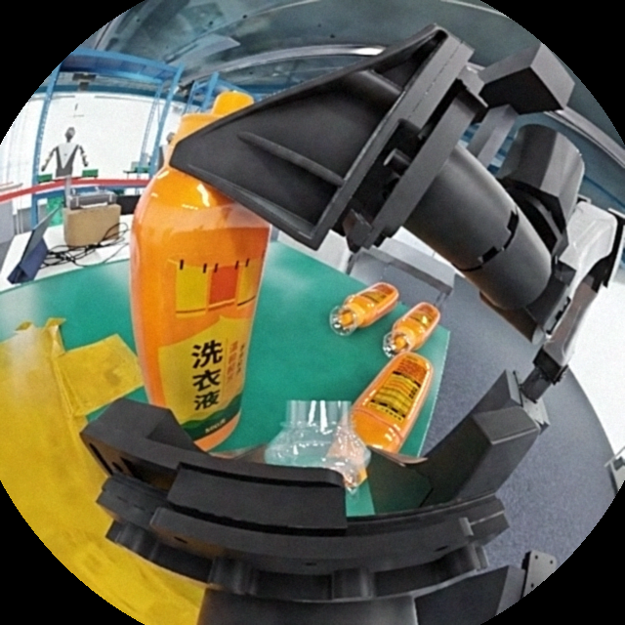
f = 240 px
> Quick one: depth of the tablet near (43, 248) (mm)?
395 millimeters
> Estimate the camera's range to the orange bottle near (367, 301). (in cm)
55.0 centimeters
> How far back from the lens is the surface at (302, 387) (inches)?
14.4 inches
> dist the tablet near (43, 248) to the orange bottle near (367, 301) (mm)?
970 millimeters
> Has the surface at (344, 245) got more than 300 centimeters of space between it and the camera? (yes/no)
no
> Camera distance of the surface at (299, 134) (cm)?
7.3 centimeters
